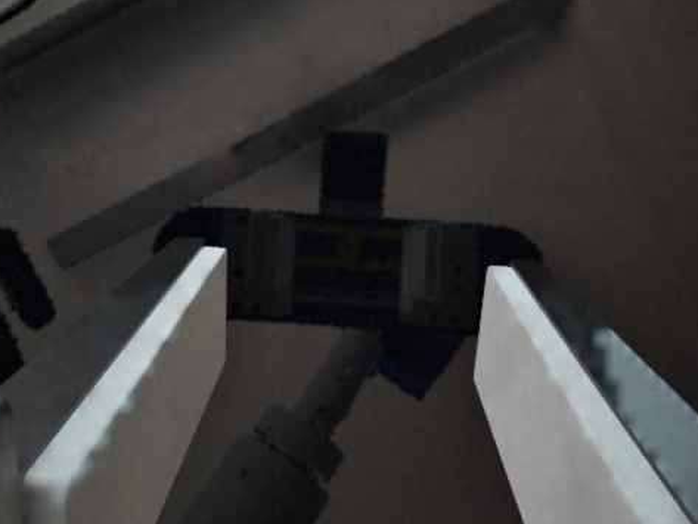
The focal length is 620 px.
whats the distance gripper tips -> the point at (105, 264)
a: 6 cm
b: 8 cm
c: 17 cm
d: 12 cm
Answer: a
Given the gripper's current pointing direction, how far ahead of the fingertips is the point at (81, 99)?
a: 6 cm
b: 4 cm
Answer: b
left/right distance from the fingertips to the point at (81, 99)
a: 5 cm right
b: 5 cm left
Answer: b
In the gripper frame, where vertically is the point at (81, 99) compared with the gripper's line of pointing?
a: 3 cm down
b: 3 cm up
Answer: b
